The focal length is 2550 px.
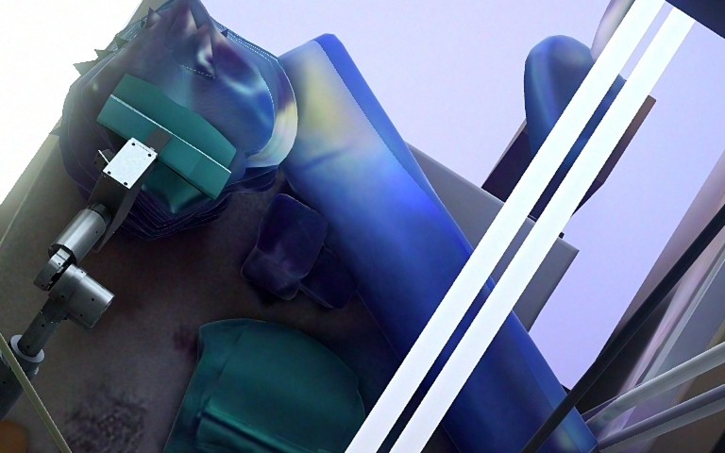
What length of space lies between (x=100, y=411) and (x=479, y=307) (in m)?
0.61

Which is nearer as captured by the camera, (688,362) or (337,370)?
(688,362)

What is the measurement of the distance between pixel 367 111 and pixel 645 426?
759mm

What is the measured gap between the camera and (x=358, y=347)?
3.93 meters

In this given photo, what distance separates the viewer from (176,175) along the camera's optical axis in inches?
143.35

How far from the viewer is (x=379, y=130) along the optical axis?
380.7 centimetres

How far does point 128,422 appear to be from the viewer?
3.88 meters

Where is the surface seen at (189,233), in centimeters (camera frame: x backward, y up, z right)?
(-393.8, -1.1, -26.7)

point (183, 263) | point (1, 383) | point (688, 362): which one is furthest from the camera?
point (183, 263)

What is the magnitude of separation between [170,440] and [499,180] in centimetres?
98.1

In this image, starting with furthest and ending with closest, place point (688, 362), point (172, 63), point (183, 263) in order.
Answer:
1. point (183, 263)
2. point (172, 63)
3. point (688, 362)

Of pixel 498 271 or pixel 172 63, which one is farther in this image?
pixel 498 271

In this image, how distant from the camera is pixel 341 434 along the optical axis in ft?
12.61

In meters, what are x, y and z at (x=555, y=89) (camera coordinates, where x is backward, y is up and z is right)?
(-4.044, 0.218, 0.306)

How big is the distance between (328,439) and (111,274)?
1.385 ft

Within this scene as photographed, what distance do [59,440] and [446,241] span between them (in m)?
1.12

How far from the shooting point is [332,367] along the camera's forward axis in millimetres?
3865

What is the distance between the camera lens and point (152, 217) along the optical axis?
3731 millimetres

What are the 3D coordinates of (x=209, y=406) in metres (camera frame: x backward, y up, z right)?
(-3.833, -0.270, -0.230)

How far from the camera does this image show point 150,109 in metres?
3.63

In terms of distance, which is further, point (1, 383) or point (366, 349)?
point (366, 349)

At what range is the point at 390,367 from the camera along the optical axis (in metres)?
3.93

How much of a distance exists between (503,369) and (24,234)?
772 mm
